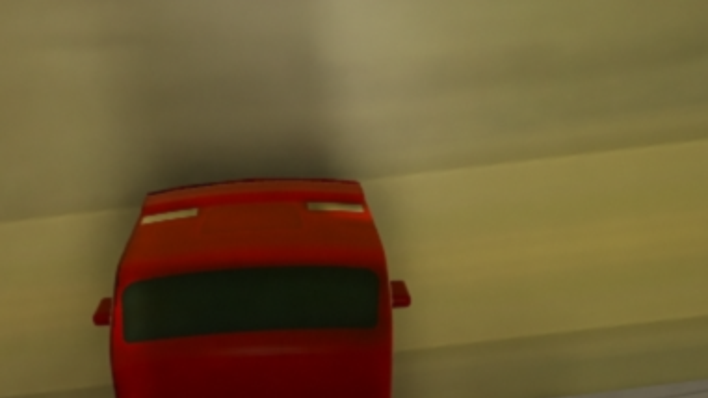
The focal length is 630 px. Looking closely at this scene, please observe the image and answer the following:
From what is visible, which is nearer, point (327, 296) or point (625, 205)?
point (327, 296)

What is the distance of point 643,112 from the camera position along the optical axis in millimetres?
128

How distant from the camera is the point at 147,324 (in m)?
0.081

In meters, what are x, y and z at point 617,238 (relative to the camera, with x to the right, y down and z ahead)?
(0.052, 0.008, 0.134)

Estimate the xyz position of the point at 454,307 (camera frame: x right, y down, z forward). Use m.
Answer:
(0.020, 0.023, 0.133)

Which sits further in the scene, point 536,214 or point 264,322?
point 536,214

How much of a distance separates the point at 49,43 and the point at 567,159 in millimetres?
99

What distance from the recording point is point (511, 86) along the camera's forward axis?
0.402ft

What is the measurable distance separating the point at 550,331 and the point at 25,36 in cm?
11.8

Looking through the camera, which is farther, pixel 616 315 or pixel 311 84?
pixel 616 315

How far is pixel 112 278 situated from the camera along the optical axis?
12.0cm

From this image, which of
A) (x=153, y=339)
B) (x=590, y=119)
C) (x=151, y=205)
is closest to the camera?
(x=153, y=339)

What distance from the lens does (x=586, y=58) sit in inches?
4.86

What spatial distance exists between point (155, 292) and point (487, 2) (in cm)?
7.8

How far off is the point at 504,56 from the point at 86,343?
0.099 meters

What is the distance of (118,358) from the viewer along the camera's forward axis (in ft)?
0.258

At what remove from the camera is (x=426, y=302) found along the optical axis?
13.2 cm

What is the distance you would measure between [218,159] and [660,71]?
84 millimetres

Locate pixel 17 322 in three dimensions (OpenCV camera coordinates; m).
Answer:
(-0.068, 0.025, 0.120)

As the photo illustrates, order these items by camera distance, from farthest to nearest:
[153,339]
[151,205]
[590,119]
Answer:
[590,119] → [151,205] → [153,339]

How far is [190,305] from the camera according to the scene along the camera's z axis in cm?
8.3

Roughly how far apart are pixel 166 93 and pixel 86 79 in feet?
0.048

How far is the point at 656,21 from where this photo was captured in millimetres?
124
